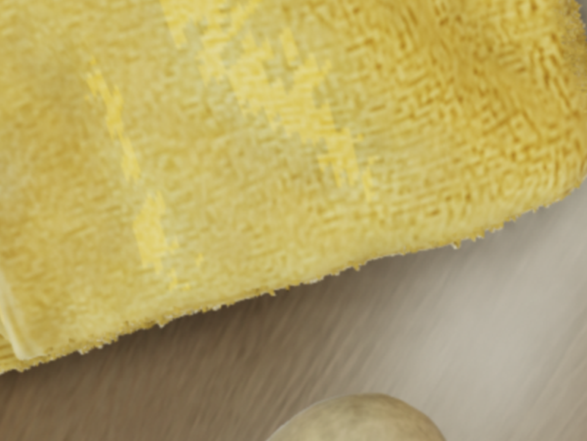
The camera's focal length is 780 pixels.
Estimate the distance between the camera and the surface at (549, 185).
Approx. 16.1 centimeters.
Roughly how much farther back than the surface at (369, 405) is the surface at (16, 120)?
Approx. 6.2 centimeters.
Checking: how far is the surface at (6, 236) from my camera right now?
Approx. 18.9 centimeters.
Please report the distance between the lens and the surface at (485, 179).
Approx. 16.1 centimeters.
